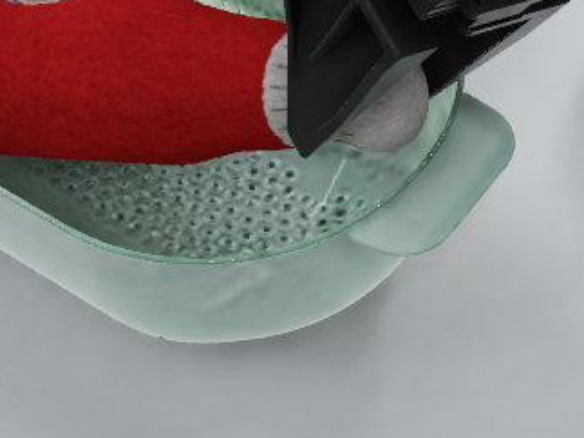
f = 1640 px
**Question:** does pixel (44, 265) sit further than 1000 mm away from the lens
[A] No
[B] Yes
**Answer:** [A] No

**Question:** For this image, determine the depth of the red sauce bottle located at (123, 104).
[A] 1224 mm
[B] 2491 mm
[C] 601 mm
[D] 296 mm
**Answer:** [C] 601 mm

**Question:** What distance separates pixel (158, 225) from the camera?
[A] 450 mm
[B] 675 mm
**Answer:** [B] 675 mm

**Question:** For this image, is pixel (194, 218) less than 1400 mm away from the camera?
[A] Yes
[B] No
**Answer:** [A] Yes

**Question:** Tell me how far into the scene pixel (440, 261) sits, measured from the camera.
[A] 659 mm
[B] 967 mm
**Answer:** [A] 659 mm

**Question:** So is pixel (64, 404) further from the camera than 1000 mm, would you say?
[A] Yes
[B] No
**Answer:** [B] No

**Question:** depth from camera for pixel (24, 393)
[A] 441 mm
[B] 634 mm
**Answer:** [B] 634 mm

